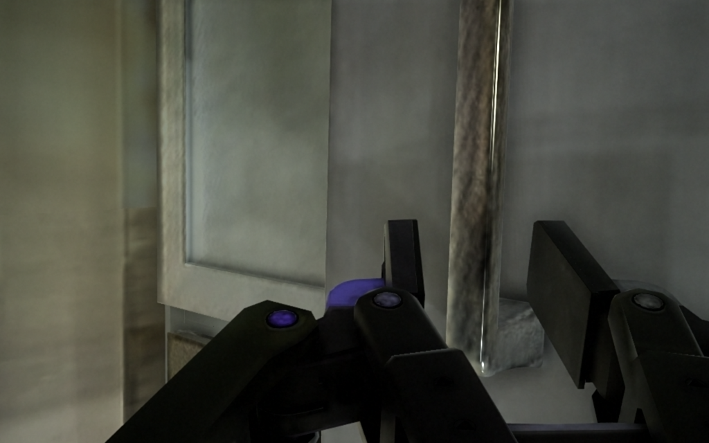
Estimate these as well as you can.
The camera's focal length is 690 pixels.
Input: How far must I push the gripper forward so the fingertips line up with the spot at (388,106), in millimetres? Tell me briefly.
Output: Around 75mm to go.
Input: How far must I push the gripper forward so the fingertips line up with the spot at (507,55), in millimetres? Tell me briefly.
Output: Around 24mm to go.
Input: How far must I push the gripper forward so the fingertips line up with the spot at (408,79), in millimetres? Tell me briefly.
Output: Around 73mm to go.
